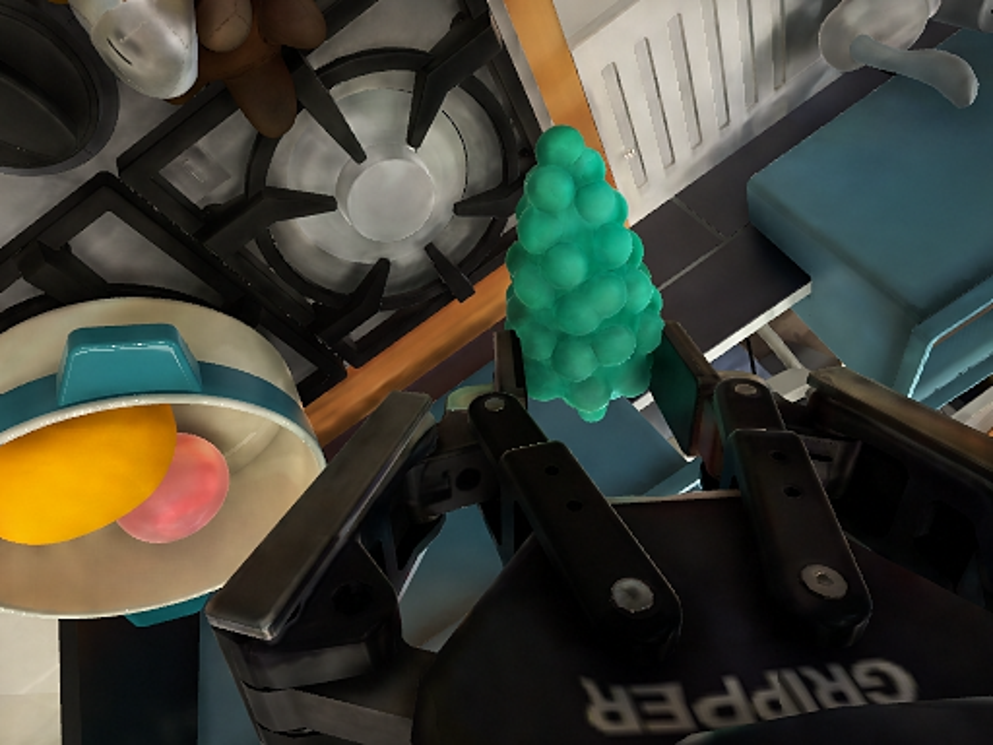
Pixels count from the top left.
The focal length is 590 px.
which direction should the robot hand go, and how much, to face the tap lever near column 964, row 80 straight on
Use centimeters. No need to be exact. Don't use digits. right by sixteen centimetres, up by seven centimetres
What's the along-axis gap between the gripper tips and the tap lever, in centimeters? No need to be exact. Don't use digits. nine centimetres
